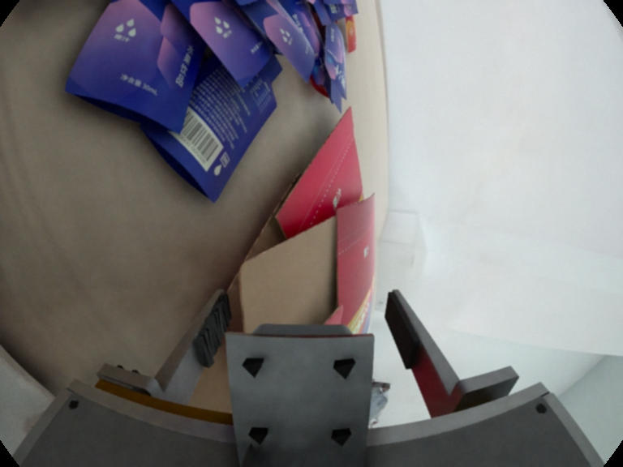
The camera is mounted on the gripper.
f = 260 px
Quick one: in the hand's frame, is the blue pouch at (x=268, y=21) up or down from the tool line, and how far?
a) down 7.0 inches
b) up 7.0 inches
b)
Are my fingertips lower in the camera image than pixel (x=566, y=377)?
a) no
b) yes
a)
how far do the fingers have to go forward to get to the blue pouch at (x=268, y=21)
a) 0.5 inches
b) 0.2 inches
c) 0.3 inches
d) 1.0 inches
d)
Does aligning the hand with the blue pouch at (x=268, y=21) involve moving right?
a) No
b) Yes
a)
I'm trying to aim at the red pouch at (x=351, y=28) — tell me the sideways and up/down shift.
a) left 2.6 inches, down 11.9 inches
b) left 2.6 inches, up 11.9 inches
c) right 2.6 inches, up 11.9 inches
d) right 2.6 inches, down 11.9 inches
c)
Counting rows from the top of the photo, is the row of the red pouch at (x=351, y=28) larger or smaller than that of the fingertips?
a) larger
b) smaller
b)
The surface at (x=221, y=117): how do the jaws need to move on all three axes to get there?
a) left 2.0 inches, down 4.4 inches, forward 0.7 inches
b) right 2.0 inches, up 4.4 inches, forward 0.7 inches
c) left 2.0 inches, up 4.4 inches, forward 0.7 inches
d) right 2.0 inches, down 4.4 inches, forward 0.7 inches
c)
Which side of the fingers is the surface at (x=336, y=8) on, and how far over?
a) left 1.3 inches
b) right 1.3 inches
b)
